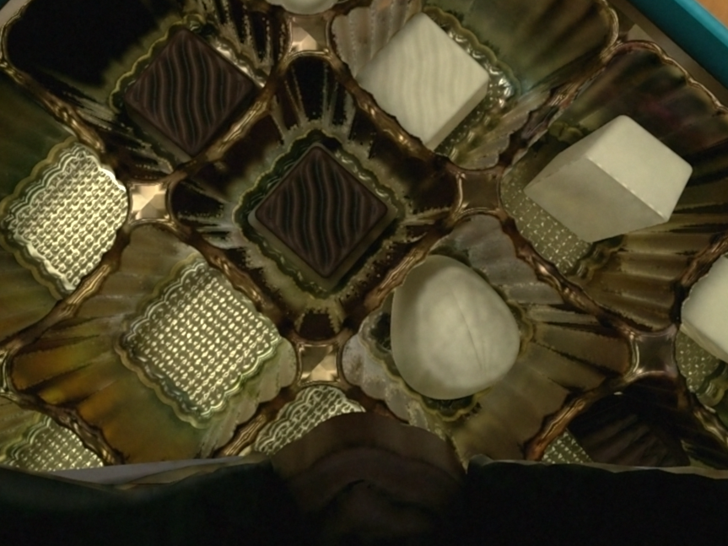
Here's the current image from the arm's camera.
**The white chocolate near (448, 356) left of the gripper?**
No

**Does the white rectangular chocolate near (612, 201) appear on the left or right relative to the tool tip? Tell me briefly.**
Right, I think.

**Lateral shift needed to align the end effector with the dark square chocolate near (316, 221) (inches)? Tell me briefly.**
Maybe 0.3 inches left.

